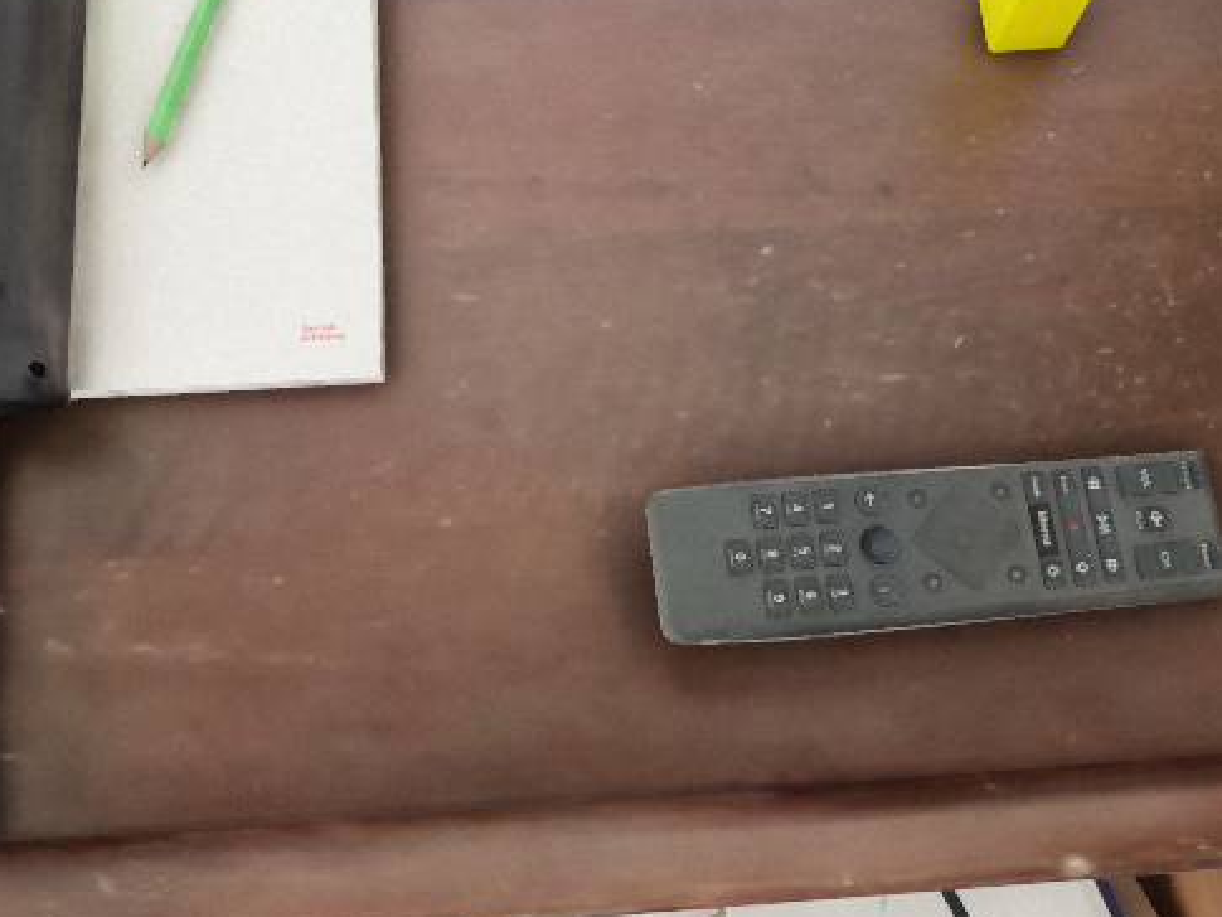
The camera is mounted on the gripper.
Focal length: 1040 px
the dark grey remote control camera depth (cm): 30.7
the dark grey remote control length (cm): 17.3
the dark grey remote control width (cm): 4.7
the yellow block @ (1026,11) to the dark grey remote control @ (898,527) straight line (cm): 19.0
